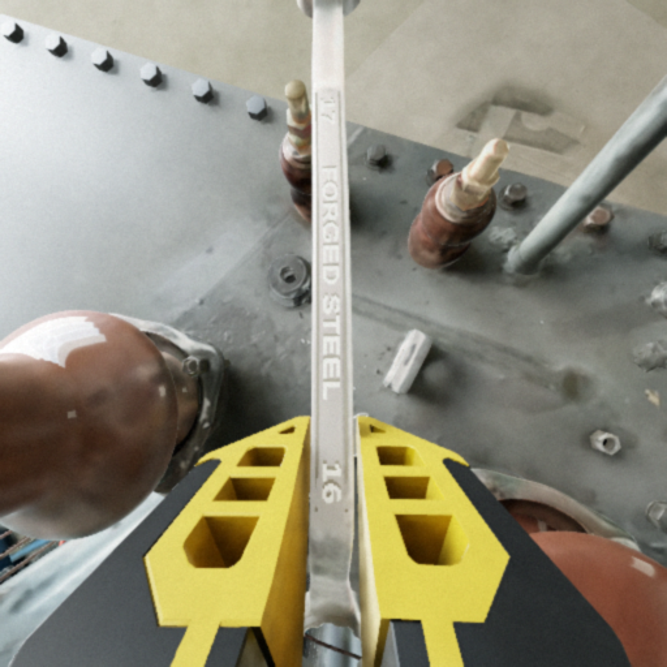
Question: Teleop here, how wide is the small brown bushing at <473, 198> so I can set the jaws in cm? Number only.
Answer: 4.6

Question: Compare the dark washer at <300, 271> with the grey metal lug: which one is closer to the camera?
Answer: grey metal lug

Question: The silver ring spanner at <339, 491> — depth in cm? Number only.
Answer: 6.9

